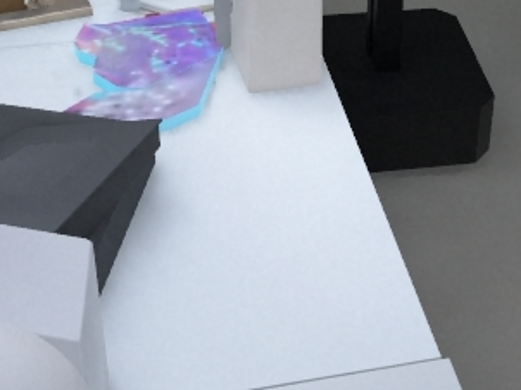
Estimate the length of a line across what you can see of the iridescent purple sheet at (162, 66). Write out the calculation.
True size ≈ 34.8 cm
Edges: (74, 52), (214, 75)
Size in the image = √((214 − 74)² + (75 − 52)²) = 142 px
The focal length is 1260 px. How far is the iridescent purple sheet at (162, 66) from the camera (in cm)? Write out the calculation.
Distance = focal length × true size / size in the image = 1260 × 34.8 / 142 = 308.8 cm
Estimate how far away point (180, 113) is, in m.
2.78
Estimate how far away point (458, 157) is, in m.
3.89
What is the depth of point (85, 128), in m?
2.51
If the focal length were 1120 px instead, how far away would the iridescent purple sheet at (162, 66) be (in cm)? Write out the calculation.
Distance = focal length × true size / size in the image = 1120 × 34.8 / 142 = 274.5 cm
